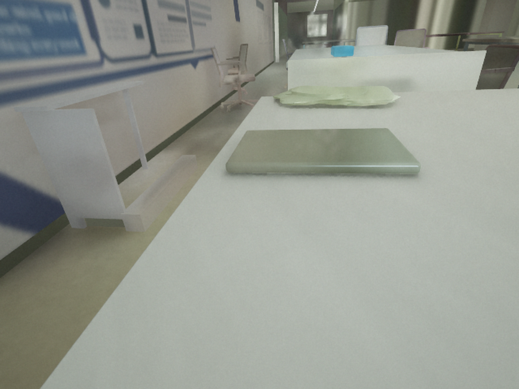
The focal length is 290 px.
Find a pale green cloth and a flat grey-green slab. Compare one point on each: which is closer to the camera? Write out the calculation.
Pale green cloth: pixel (378, 96), depth ≈ 55.9 cm
Flat grey-green slab: pixel (342, 145), depth ≈ 33.6 cm
Depths: 33.6 < 55.9
Closer: flat grey-green slab
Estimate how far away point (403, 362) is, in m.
0.124
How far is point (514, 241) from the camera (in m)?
0.190
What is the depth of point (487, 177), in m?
0.274
